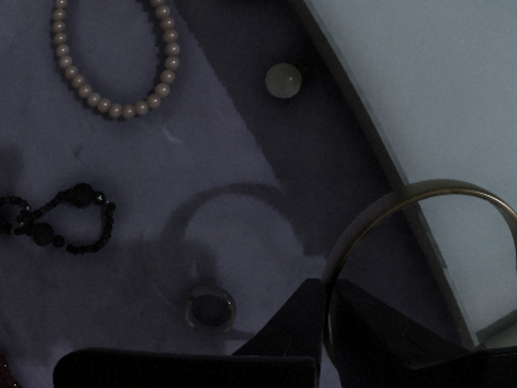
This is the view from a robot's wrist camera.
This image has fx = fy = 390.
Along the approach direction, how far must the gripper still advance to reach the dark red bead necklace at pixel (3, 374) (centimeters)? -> 4.1cm
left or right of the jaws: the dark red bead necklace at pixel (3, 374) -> left
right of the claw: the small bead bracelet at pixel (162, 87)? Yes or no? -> no
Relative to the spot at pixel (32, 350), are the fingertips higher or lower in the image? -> higher
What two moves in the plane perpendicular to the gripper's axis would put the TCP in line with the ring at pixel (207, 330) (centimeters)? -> 4.5cm to the left, 4.1cm down
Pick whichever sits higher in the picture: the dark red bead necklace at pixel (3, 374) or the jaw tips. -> the jaw tips
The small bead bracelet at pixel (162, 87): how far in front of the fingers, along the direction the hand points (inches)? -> 1.9in
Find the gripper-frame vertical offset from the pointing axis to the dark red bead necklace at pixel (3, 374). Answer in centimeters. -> 7.8cm down
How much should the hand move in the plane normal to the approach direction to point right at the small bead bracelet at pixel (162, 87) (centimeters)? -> 5.6cm to the left, 6.1cm up
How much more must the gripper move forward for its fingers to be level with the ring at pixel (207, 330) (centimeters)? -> 4.3cm
